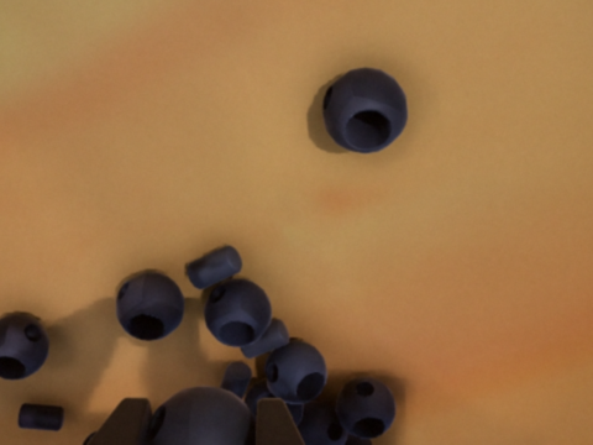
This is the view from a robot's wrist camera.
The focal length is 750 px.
How far does the camera sit from the bead at [146, 308]?
[A] 7.4 inches
[B] 14.9 inches
A
Measure the width of the black bead at [349, 103] from the image.
[A] 1.2 inches
[B] 2.2 inches
[C] 0.7 inches
[D] 4.0 inches
C
will need to grip the bead at [146, 308], how wide is it
(Unit: inches)
0.7 inches.
Which object has the greater depth, the small black cylinder at [42, 422] or the black bead at [349, 103]?
[A] the small black cylinder
[B] the black bead
A
